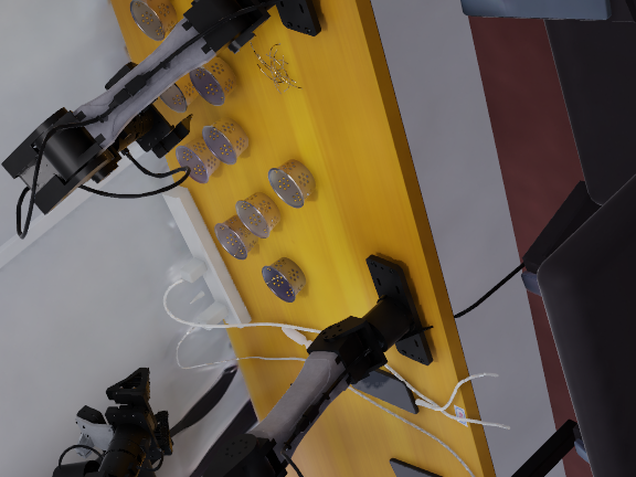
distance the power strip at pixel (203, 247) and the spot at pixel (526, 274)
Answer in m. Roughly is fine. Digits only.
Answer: 0.6
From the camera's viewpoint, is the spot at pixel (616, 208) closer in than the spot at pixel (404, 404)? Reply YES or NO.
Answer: YES
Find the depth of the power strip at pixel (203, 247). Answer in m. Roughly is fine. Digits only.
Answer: 3.5
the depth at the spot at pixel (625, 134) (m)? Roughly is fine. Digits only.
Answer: 3.0
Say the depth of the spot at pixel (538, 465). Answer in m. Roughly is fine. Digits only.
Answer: 4.5
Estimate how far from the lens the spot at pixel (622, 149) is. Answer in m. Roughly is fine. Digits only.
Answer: 3.0
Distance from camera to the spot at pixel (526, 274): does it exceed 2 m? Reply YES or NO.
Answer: YES
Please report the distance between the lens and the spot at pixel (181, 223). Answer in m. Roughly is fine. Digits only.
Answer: 3.5
